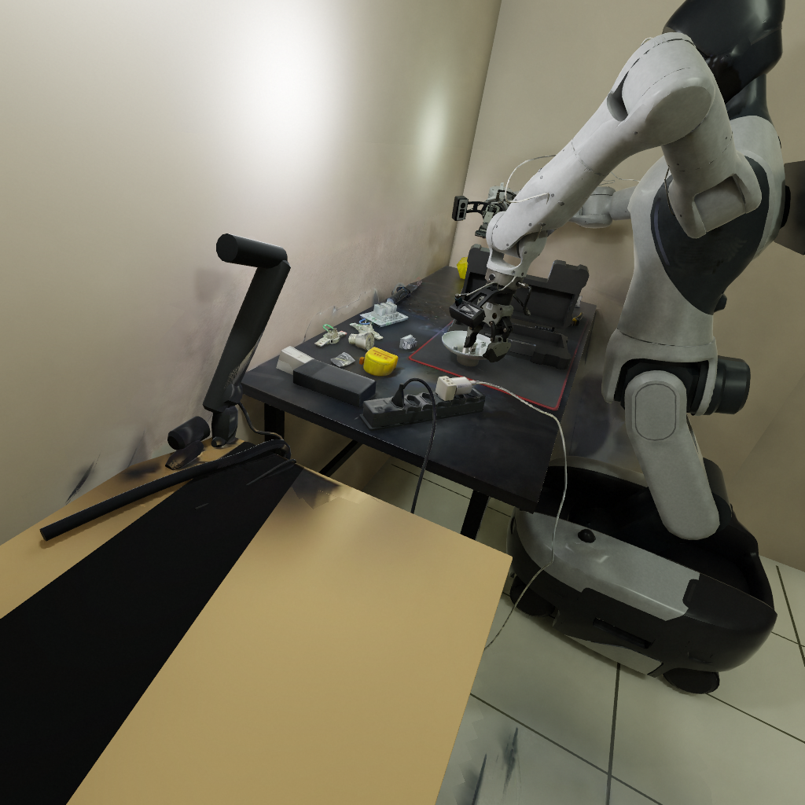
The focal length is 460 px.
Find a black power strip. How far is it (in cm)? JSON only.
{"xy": [417, 409], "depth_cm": 85.2}
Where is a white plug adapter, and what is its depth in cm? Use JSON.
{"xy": [460, 386], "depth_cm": 87.8}
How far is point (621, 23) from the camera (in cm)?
138.2
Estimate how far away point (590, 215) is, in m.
1.462
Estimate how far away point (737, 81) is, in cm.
91.6
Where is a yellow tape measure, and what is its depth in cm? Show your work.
Pixel: (380, 358)
Edge pixels: (363, 356), (394, 369)
Size in the image = sqrt((394 - 363)^2 + (369 - 356)^2) = 34 px
Real size: about 7.4 cm
Distance from the camera = focal length * real size / size in the image = 460 * 7.4 / 34 = 100.1 cm
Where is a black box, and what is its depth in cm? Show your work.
Pixel: (342, 383)
Edge pixels: (295, 368), (372, 395)
Size in the image = sqrt((372 - 295)^2 + (395 - 368)^2) = 82 px
Real size: about 16.1 cm
Distance from the camera = focal length * real size / size in the image = 460 * 16.1 / 82 = 90.3 cm
